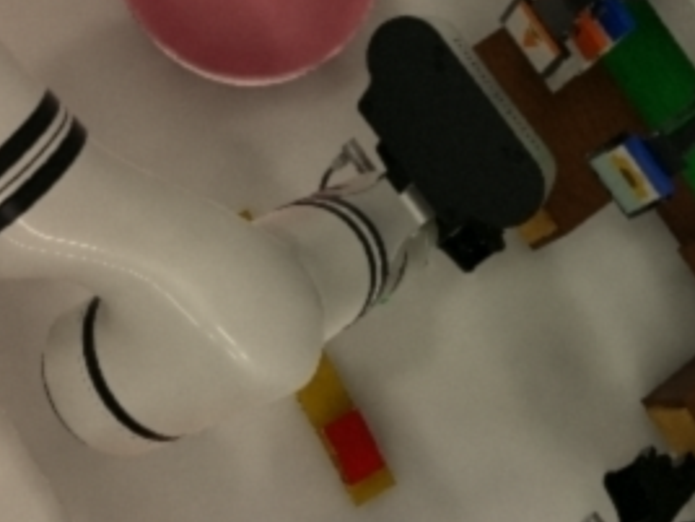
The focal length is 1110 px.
Operator: Let me know the depth of the sunflower card at <649, 177>. (Unit: cm) Roughly is fine. Tell me briefly.
Robot: About 49 cm.
Operator: Give me the depth of the carrot display holder at <543, 50>. (Unit: cm) Roughly is fine. Tell me briefly.
Robot: Roughly 52 cm.
Operator: what depth is the yellow bar at <351, 450> at
(Unit: cm) Roughly is fine. Tell me briefly.
Robot: About 64 cm from the camera.
Operator: Along the viewing direction, how far away is point <175, 94>, in cm? Roughly is fine. Tell me briefly.
Robot: Close to 68 cm.
Operator: What's the distance to point <403, 507> from the camera position, in cm? Roughly is fine. Tell me briefly.
Robot: It's roughly 67 cm from the lens.
